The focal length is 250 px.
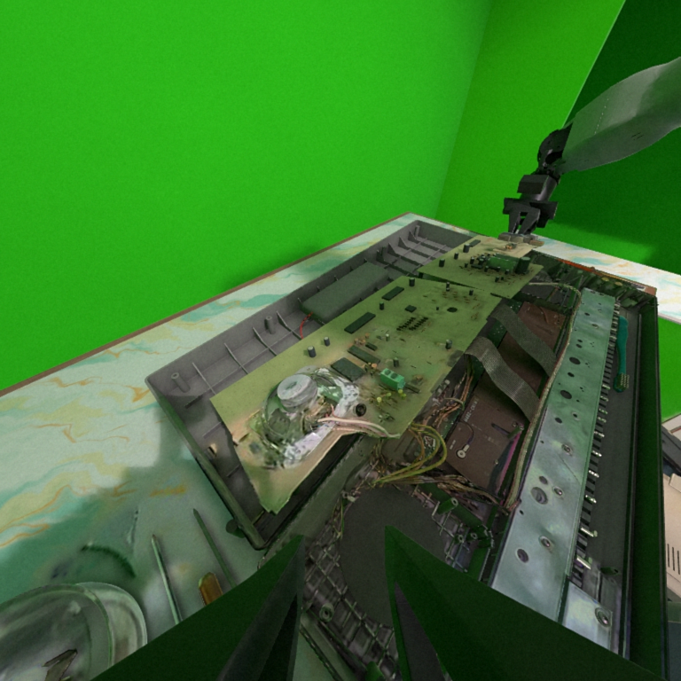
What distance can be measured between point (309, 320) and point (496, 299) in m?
0.295

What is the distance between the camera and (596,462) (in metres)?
0.268

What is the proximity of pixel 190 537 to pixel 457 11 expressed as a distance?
142.4 centimetres

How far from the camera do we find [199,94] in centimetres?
46.6

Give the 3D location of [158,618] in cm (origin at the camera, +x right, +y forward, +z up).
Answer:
(-14.7, 20.2, -22.5)

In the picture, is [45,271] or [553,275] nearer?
[45,271]

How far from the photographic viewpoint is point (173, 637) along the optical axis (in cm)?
3.6

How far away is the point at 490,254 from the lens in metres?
0.499

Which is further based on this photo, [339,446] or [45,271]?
[45,271]

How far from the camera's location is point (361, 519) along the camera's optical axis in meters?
0.240

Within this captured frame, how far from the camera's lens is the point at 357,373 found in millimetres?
290

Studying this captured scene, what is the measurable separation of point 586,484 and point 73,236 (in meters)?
0.823

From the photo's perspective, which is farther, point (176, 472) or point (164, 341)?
point (164, 341)

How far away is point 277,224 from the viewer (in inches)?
28.22

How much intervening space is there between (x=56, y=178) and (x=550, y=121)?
4.648 ft

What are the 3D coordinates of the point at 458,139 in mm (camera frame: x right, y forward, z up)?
(531, 1118, 900)

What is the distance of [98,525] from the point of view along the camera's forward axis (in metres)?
0.243
